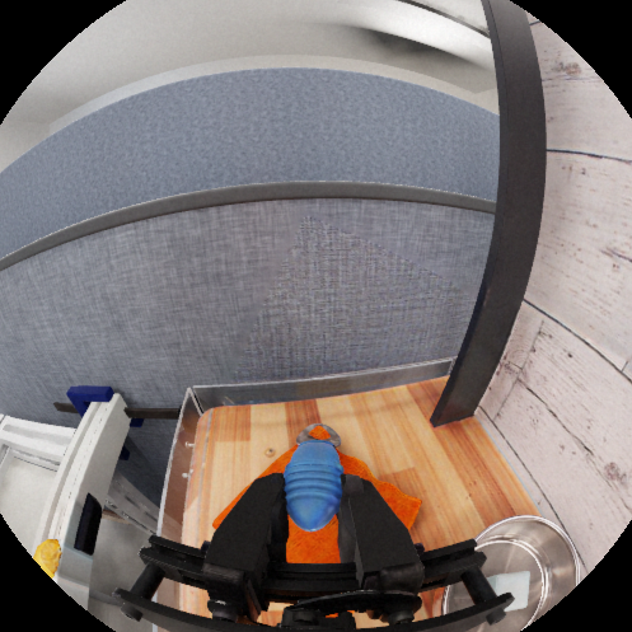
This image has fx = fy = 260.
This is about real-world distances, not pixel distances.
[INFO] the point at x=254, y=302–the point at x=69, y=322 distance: 21.1 centimetres.
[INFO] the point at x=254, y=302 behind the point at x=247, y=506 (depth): 14.7 centimetres.
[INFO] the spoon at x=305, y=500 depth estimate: 7.0 centimetres.
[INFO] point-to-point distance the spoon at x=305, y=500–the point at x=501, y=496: 16.8 centimetres.
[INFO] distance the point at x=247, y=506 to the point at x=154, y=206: 19.8 centimetres.
